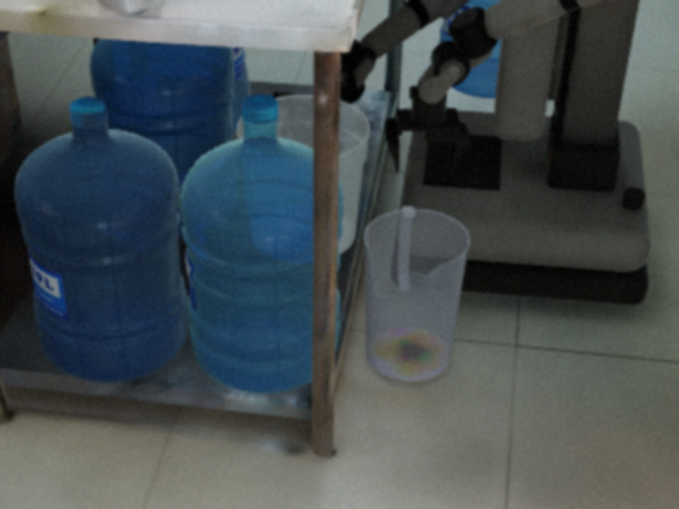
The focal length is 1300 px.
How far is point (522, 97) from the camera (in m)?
2.399
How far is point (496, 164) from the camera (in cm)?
257.9
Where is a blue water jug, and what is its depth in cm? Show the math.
Position in the image: (136, 313)
Opposite edges: (87, 126), (124, 380)
Apparent size = √((124 − 87)² + (380 − 126)²) = 257 px
Actual size ≈ 44.1 cm
Depth = focal length × actual size ÷ apparent size = 1300 × 44.1 ÷ 257 = 223.1 cm
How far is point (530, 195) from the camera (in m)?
2.505
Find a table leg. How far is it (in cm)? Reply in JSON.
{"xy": [323, 301], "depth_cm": 202.7}
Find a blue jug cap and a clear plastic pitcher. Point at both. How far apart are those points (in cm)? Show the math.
Blue jug cap: pixel (260, 110), depth ≈ 197.0 cm
Clear plastic pitcher: pixel (398, 241), depth ≈ 238.2 cm
Gap across the image ≈ 29.0 cm
Depth gap = 238.2 − 197.0 = 41.2 cm
Distance = √(gap across the image² + depth gap²) = √(29.0² + 41.2²) = 50.4 cm
